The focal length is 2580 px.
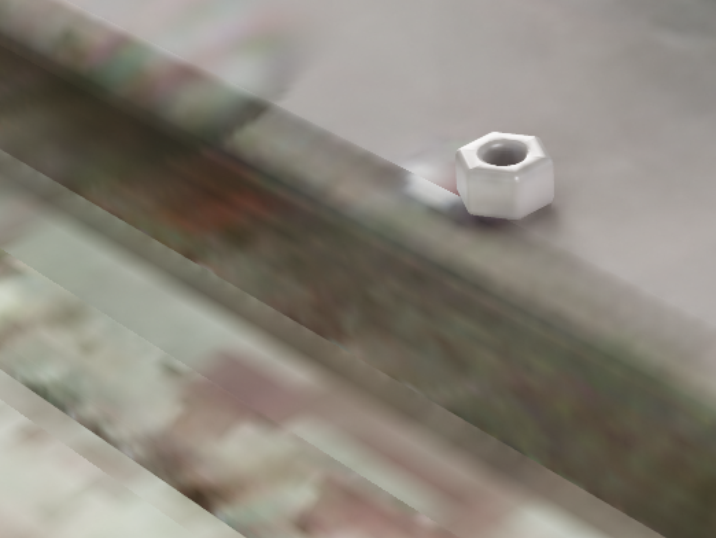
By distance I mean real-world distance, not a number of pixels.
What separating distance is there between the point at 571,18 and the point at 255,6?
1.55 inches

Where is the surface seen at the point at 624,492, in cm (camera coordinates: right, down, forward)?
(2.7, 2.3, 26.4)

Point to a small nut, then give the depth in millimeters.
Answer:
(501, 184), 268 millimeters

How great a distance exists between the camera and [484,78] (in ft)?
0.978

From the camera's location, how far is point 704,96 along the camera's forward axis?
0.955 ft

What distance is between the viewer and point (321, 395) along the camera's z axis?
287mm

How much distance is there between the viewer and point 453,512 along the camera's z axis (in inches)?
10.54

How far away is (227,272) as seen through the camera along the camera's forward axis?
308mm

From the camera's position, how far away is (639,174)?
0.910 ft

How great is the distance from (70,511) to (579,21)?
0.277ft

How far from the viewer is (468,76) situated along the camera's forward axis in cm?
29.9

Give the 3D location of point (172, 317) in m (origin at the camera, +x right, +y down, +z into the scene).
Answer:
(-0.022, 0.006, 0.303)

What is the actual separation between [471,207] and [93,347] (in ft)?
0.177

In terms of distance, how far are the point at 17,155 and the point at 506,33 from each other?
0.231ft

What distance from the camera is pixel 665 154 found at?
28.1 centimetres
